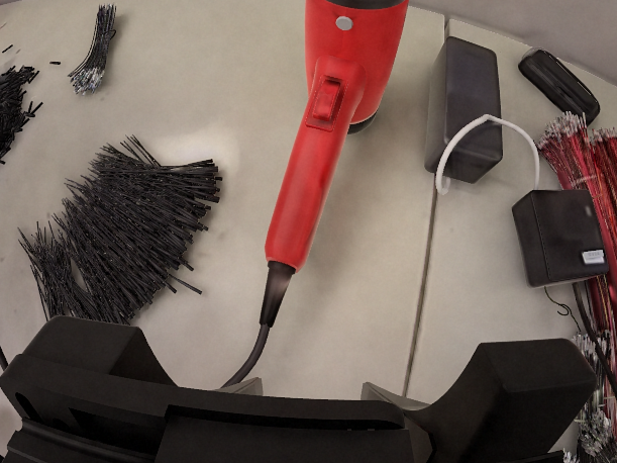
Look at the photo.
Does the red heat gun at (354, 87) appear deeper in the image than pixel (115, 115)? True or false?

False

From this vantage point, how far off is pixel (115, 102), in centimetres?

33.3 cm

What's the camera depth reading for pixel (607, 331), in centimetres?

23.9 cm

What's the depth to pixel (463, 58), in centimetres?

28.8 cm

